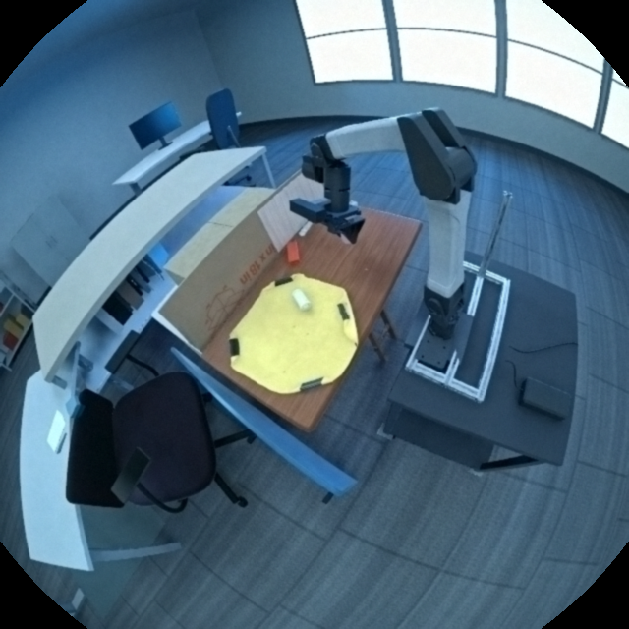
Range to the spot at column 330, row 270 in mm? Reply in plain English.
Its depth is about 692 mm.

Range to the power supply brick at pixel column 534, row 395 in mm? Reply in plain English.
Its depth is about 425 mm.

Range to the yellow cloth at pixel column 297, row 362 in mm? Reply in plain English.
Its depth is about 560 mm.

